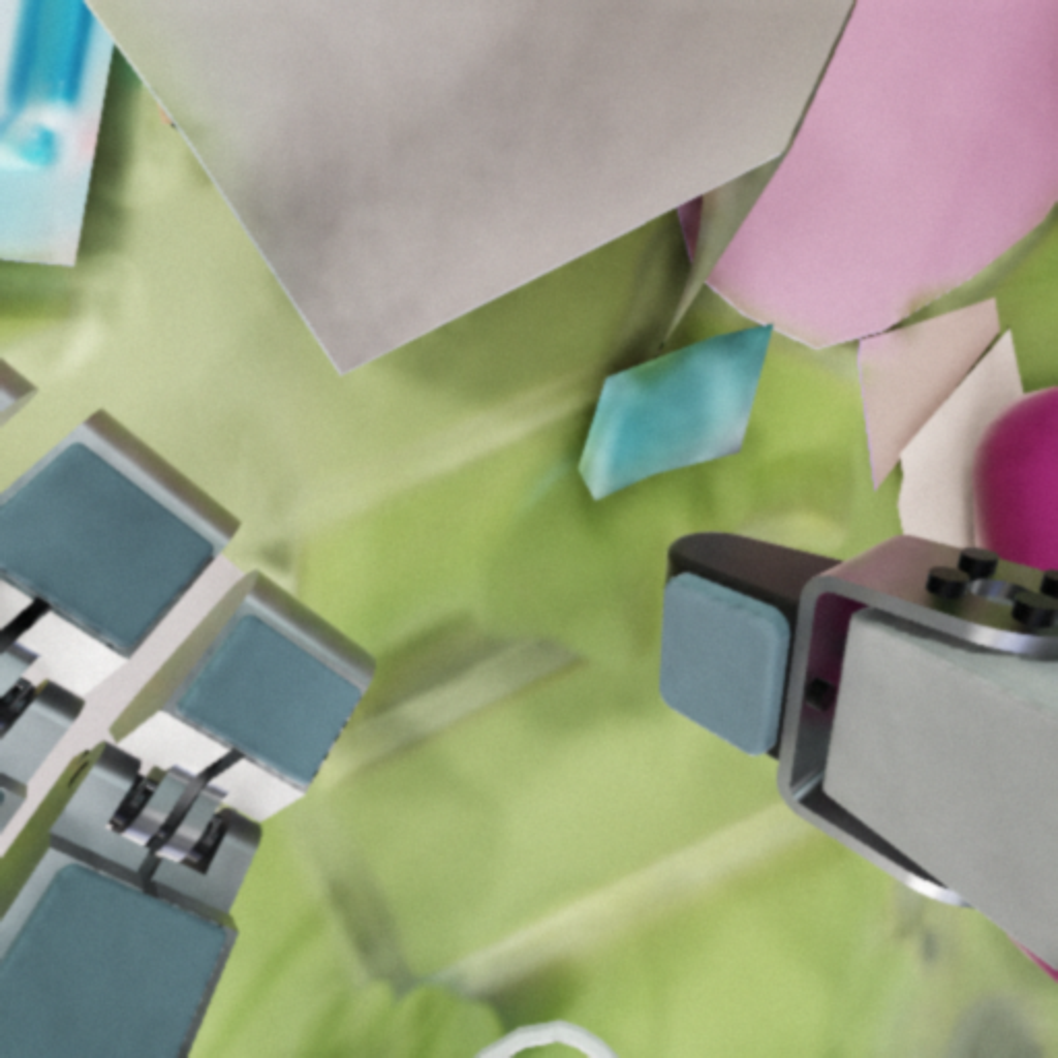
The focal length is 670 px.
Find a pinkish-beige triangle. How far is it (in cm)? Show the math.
Position in the image: (901, 401)
Edge pixels: (863, 338), (944, 401)
Span in the image = sqrt((944 - 863)**2 + (401 - 338)**2) = 103 px
Actual span ~ 2.6 cm
Distance from the camera = focal length * actual span / span in the image = 670 * 2.6 / 103 = 16.9 cm
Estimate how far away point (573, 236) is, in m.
0.073
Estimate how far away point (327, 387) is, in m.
0.178
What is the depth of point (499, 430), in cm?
17.8
